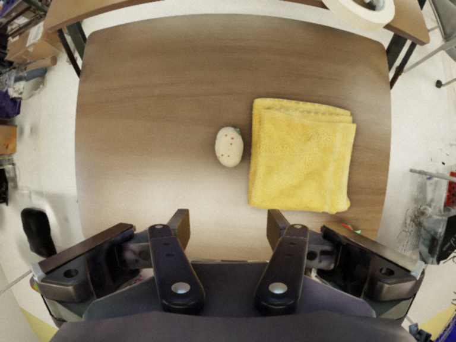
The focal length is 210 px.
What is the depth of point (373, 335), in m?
0.014
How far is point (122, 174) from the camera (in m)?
0.343
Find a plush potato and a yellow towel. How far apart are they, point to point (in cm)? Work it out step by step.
Plush potato: at (226, 145), depth ≈ 29.8 cm
Yellow towel: at (286, 130), depth ≈ 30.8 cm
Offset in the image plane ≈ 9.5 cm
Depth offset = 30.8 − 29.8 = 1.0 cm
Total distance = √(offset in the image plane² + depth offset²) = √(9.5² + 1.0²) = 9.6 cm
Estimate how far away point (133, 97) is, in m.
0.325
